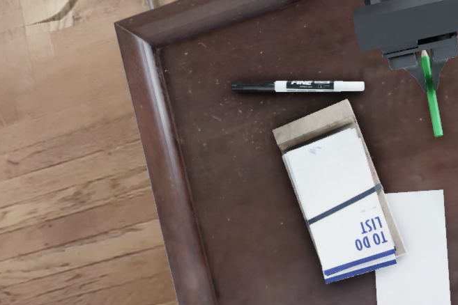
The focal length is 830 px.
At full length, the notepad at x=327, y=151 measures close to 16.5 cm.
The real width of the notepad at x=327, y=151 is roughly 8.0 cm.
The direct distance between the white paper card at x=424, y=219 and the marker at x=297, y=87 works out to 18.2 cm.
